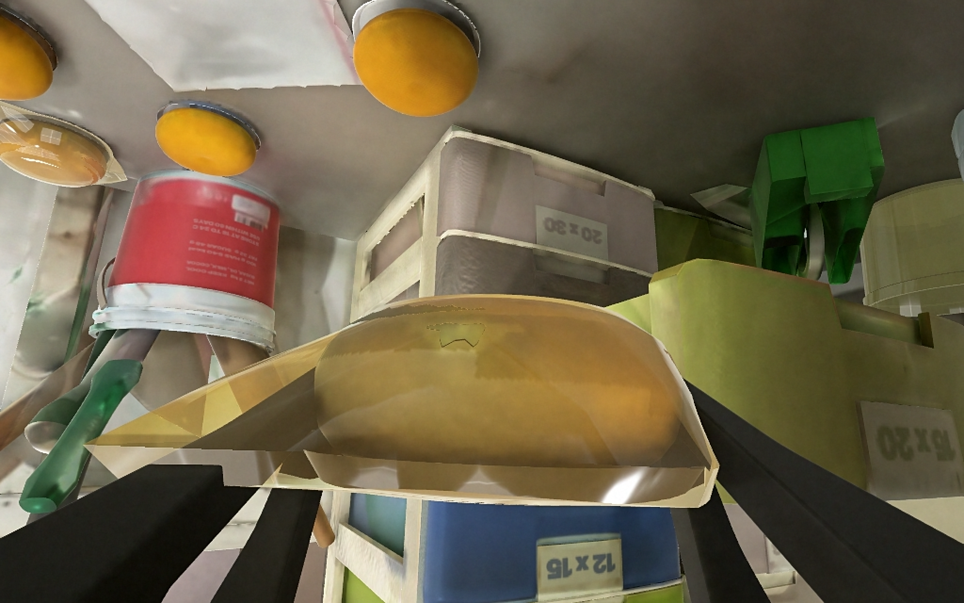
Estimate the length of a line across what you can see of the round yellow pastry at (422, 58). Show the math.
Physical size: about 8.4 cm
Edge pixels: (353, 58), (477, 58)
Size in pixels = 477 - 353 = 124 px
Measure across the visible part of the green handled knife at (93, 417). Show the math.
Physical size: about 19.1 cm
Edge pixels: (32, 513), (150, 328)
Size in pixels = sqrt((150 - 32)^2 + (513 - 328)^2) = 219 px
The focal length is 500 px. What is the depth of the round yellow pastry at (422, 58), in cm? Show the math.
Depth = focal length * physical size / size in pixels = 500 * 8.4 / 124 = 33.9 cm
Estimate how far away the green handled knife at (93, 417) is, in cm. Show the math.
Depth = focal length * physical size / size in pixels = 500 * 19.1 / 219 = 43.6 cm
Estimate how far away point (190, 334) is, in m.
0.577
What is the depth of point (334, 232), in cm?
71.0
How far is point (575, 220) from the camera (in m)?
0.483
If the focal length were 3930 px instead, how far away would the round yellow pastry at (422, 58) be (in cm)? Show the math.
Depth = focal length * physical size / size in pixels = 3930 * 8.4 / 124 = 266.2 cm
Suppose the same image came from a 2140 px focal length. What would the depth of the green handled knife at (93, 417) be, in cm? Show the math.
Depth = focal length * physical size / size in pixels = 2140 * 19.1 / 219 = 186.6 cm
